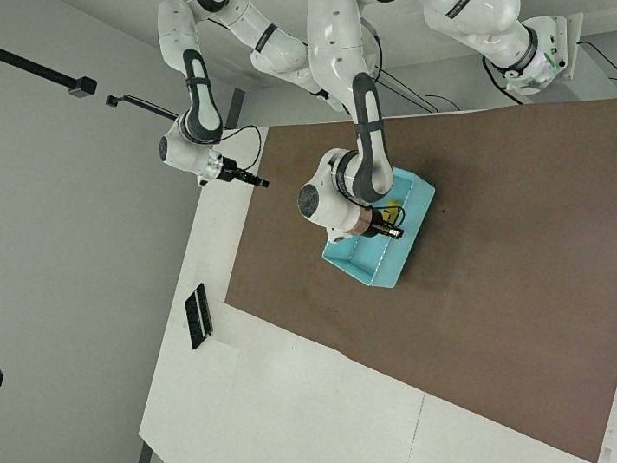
Query: Depth check: is the black ribbed slab seen at (x=199, y=299) in front of the spot at (x=366, y=338) from the camera's point of view? Reply YES or NO.
Result: NO.
Query: Please compare the spot at (x=539, y=127) and the spot at (x=554, y=392) and say which is nearer to the camera. Tell me briefly.
Result: the spot at (x=554, y=392)
Query: Would you say the spot at (x=523, y=200) or the spot at (x=296, y=315) is farther from the camera? Tell me briefly.
Result: My answer is the spot at (x=296, y=315).
Query: what depth is the spot at (x=424, y=77) at
No need to be exact. Tell me briefly.
Result: Close to 2.7 metres.
Query: Straight-line distance, the spot at (x=296, y=315) to the black ribbed slab seen at (x=199, y=299)? No need to be exact. Tell me briefly.
Result: Just about 0.7 metres.
Query: Estimate the distance from the camera to the spot at (x=533, y=371). No need to be exact. Tell me briefly.
Result: It's roughly 1.1 metres from the lens.
